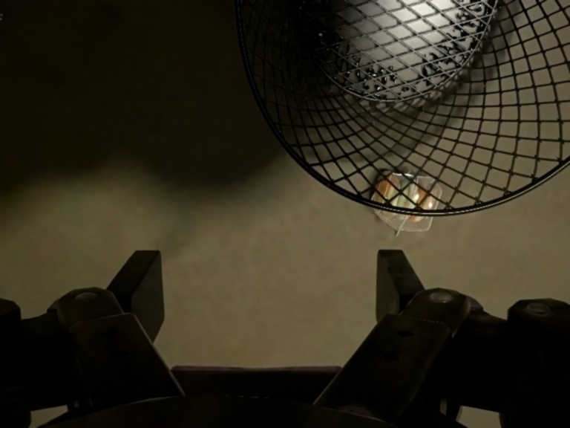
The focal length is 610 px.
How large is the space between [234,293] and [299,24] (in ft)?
0.579

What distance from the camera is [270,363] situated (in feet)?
1.411

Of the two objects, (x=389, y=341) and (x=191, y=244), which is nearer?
(x=389, y=341)

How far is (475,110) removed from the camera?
0.364 metres

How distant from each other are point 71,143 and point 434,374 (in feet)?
1.041

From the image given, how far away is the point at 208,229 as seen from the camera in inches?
15.39

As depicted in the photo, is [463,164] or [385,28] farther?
[463,164]

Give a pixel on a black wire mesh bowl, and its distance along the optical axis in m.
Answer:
(443, 212), 0.275 m

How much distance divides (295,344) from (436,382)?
32.5cm

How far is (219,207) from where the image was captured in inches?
15.17

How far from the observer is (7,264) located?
1.307 ft

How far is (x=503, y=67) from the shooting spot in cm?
35.4

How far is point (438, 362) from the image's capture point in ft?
0.329

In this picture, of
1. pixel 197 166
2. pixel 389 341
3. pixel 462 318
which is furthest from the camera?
pixel 197 166

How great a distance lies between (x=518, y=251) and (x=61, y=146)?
29.5 cm

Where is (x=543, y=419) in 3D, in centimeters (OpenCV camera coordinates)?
(5.2, 4.2, 12.4)

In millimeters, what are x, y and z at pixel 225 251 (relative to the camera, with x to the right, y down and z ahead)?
(-38, 24, 397)

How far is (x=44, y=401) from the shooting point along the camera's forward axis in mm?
127
